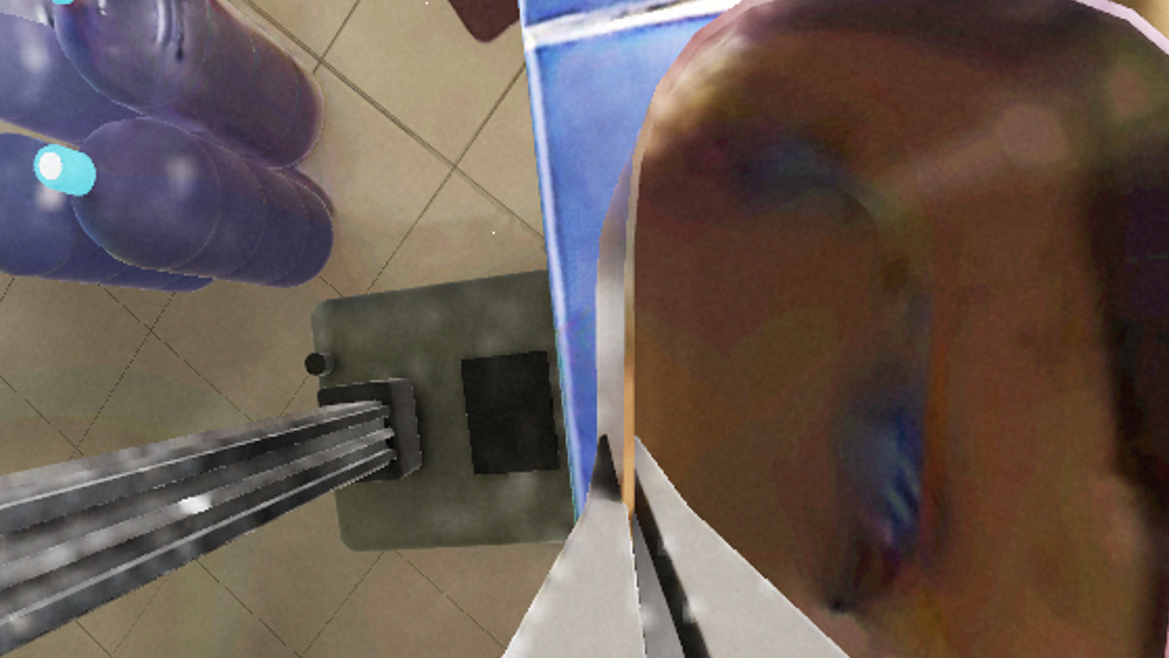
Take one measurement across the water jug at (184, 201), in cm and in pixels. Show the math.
Actual size ≈ 22.3 cm
Edge pixels: (153, 269), (212, 142)
Size in pixels = √((212 − 153)² + (269 − 142)²) = 140 px
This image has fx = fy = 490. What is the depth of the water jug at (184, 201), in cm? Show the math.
Depth = focal length × actual size ÷ size in pixels = 490 × 22.3 ÷ 140 = 78.0 cm
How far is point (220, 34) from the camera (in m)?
0.778
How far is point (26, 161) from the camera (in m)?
0.756
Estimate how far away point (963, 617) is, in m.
0.147
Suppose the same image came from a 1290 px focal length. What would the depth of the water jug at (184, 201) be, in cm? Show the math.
Depth = focal length × actual size ÷ size in pixels = 1290 × 22.3 ÷ 140 = 205.5 cm
